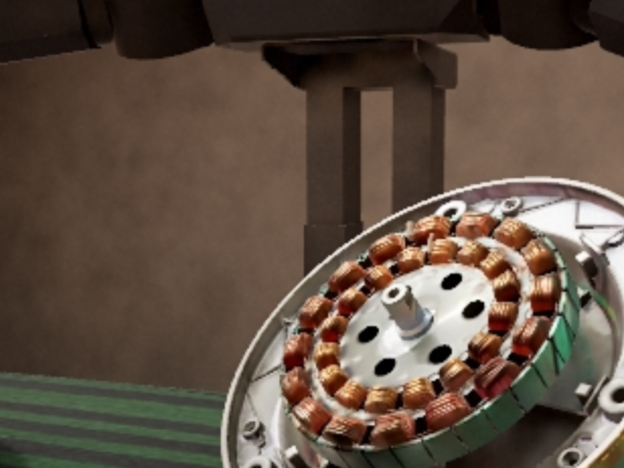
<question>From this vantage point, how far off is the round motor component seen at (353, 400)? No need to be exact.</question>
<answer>approx. 17 in</answer>
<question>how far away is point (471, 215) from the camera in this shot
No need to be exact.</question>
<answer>approx. 19 in</answer>
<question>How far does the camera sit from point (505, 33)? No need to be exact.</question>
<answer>approx. 42 in</answer>
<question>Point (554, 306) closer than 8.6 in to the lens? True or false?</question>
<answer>false</answer>
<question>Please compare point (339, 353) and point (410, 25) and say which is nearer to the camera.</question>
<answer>point (339, 353)</answer>
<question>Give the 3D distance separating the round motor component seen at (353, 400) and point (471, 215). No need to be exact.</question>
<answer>approx. 4 in</answer>
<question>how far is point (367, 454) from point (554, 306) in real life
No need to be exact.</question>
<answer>approx. 3 in</answer>
